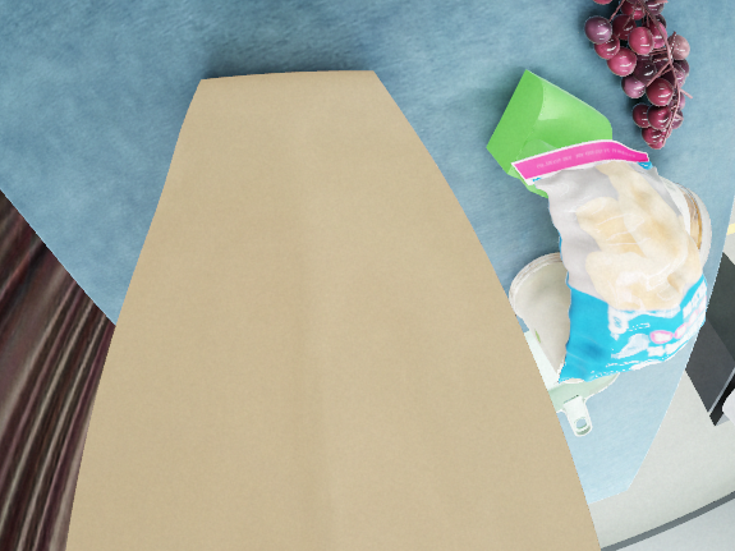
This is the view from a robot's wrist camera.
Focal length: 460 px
How much distance separates the camera from the blue snack bag seen at [649, 244]?
Options: 6 cm | 22 cm | 12 cm
22 cm
How much distance separates the camera from point [306, 37]?
Options: 7 cm | 24 cm | 13 cm
24 cm
How much distance separates the camera from point [97, 510]?
Options: 11 cm | 7 cm
7 cm
How much distance separates the camera from the brown paper bag seen at [302, 214]?
Options: 57 cm | 30 cm | 16 cm
16 cm
How much distance separates the camera from point [410, 31]?
Options: 12 cm | 49 cm | 98 cm | 25 cm
25 cm
